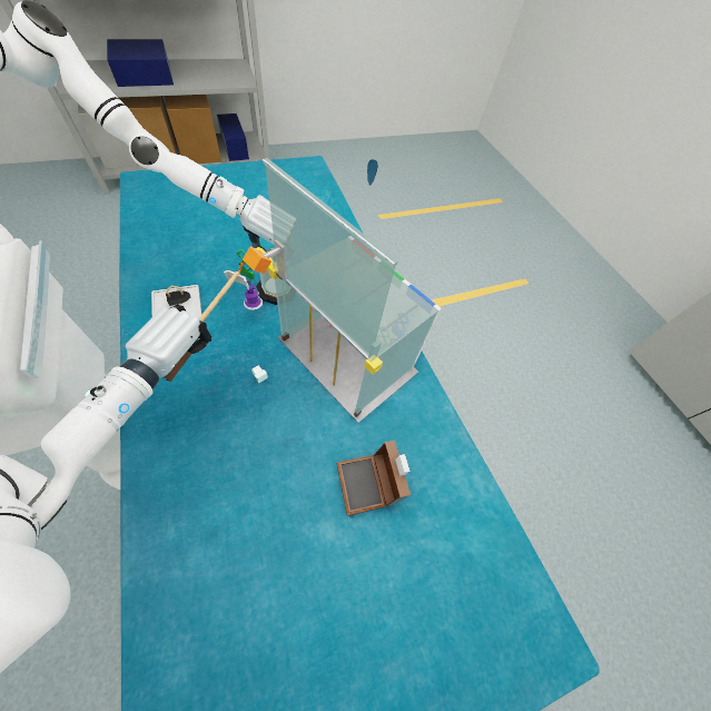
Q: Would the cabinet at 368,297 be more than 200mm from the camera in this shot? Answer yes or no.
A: Yes.
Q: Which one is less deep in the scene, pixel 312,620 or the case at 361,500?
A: Pixel 312,620.
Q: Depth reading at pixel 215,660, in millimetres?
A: 531mm.
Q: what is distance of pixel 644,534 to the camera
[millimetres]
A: 1395mm.
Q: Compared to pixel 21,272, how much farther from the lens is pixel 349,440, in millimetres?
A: 219mm.
